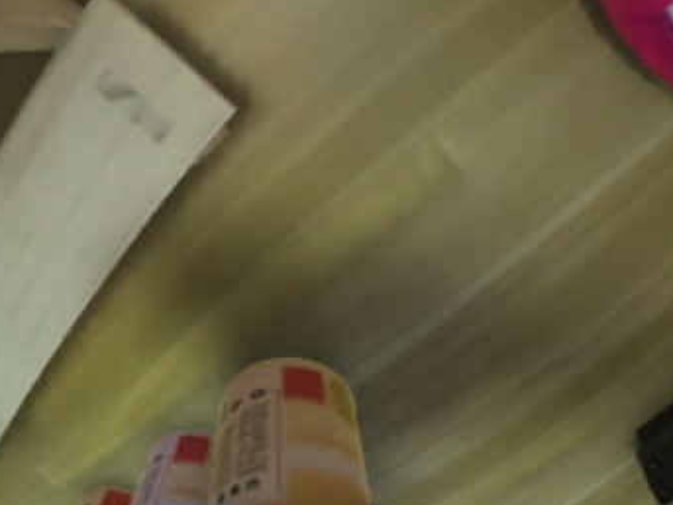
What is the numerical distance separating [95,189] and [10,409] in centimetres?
12.3

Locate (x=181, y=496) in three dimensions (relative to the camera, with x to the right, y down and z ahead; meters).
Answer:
(-0.072, 0.115, 0.217)

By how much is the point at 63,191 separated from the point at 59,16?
0.07 m

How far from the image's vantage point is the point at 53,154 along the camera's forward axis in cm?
16.4

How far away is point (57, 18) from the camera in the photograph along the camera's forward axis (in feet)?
0.50

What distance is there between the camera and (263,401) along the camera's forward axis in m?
0.20

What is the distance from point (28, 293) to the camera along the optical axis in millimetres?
183

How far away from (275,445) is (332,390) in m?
0.04

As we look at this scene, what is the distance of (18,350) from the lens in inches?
7.56

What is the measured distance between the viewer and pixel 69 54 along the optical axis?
0.15 m

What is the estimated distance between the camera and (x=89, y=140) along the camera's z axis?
0.538 feet

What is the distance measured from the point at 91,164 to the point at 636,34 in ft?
0.70

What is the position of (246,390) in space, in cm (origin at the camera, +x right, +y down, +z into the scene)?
(-3.8, 5.7, 20.9)

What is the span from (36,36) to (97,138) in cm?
4.3

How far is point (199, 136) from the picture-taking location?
0.17 m

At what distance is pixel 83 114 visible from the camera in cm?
16.1

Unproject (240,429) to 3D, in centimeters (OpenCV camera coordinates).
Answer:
(-3.6, 6.8, 18.8)
